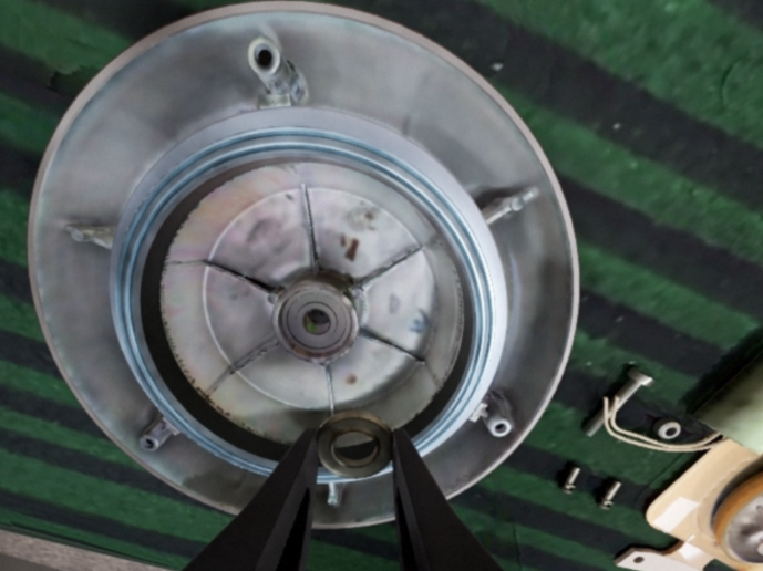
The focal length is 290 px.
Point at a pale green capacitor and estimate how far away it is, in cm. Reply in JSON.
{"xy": [742, 413], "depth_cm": 14.6}
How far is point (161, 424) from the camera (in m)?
0.133
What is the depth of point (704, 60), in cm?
11.5
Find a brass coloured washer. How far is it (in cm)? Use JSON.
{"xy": [372, 424], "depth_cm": 8.8}
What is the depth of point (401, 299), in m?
0.141
